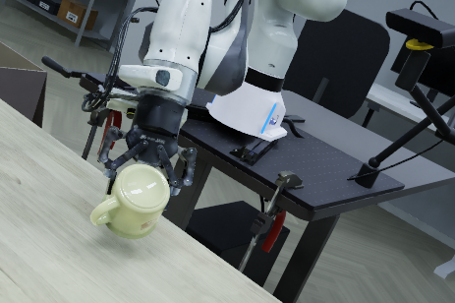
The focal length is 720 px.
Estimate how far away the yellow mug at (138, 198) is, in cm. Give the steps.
True size ≈ 12.0 cm
Edge pixels: (114, 232), (158, 171)
Size in pixels = sqrt((158 - 114)^2 + (232 - 171)^2) = 75 px
Distance = focal length * true size / size in pixels = 720 * 12.0 / 75 = 115.2 cm
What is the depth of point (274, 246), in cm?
252.5
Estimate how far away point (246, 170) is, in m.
1.486
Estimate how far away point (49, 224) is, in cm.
112.1
